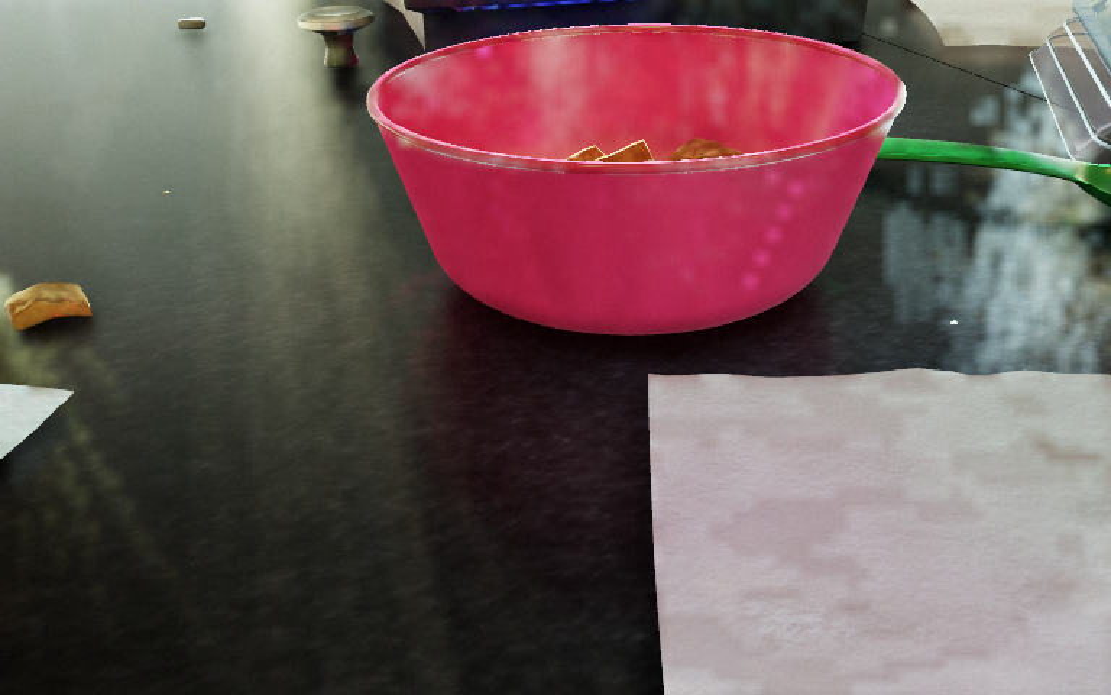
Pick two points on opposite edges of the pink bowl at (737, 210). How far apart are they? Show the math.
Real size: about 9.4 cm
Edges: (402, 180), (866, 180)
Apparent size = 866 - 402 = 464 px
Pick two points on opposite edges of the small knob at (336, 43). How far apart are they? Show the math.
Real size: about 2.6 cm
Edges: (336, 5), (336, 68)
Apparent size = 68 - 5 = 63 px
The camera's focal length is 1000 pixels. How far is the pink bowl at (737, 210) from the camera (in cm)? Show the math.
Distance = focal length * real size / apparent size = 1000 * 9.4 / 464 = 20.3 cm
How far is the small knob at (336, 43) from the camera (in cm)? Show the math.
Distance = focal length * real size / apparent size = 1000 * 2.6 / 63 = 41.3 cm
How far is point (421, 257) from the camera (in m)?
0.259
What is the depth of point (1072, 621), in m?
0.137
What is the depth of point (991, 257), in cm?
24.9
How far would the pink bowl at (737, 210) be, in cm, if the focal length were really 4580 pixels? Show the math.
Distance = focal length * real size / apparent size = 4580 * 9.4 / 464 = 92.8 cm
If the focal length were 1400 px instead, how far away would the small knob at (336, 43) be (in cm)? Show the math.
Distance = focal length * real size / apparent size = 1400 * 2.6 / 63 = 57.8 cm
